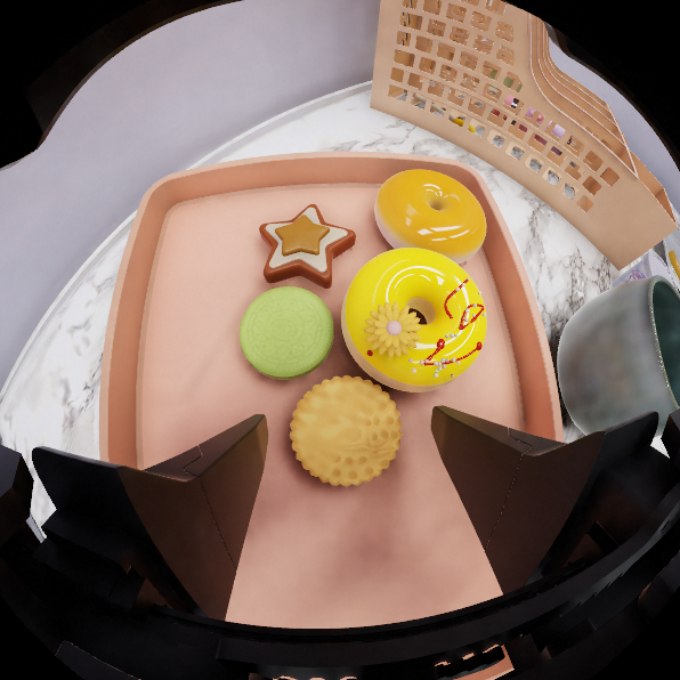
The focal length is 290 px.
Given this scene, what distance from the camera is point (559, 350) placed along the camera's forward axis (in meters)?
0.143

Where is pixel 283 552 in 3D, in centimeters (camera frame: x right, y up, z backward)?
(-2.6, -10.0, -10.8)

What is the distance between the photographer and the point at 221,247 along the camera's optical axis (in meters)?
0.154

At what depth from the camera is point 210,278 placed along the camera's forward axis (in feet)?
0.485

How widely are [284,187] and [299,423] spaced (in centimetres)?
14.7

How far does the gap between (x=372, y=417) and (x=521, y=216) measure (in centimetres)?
21.7

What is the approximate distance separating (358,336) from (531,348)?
3.68 inches

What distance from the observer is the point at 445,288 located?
117mm

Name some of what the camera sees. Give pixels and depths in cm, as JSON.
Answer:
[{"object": "green round cookie", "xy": [288, 334], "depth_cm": 13.2}, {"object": "orange divided storage rack", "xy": [620, 226], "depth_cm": 16.2}, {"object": "yellow donut", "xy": [454, 346], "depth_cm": 10.8}, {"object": "orange donut", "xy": [442, 199], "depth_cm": 14.2}, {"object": "round sandwich cookie", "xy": [363, 421], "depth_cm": 11.6}, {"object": "brown star cookie", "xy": [307, 232], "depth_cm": 14.0}]

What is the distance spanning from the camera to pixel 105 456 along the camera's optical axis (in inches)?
3.77

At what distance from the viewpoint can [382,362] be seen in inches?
4.33

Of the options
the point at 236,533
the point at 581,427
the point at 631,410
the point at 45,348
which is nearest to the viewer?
the point at 236,533

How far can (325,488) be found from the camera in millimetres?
119

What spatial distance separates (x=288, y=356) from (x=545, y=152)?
26.9 centimetres

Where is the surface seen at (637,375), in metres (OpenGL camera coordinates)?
(0.138, -0.016, -0.082)

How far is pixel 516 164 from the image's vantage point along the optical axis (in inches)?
7.88

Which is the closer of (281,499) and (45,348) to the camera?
(281,499)

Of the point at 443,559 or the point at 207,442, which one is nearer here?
the point at 207,442
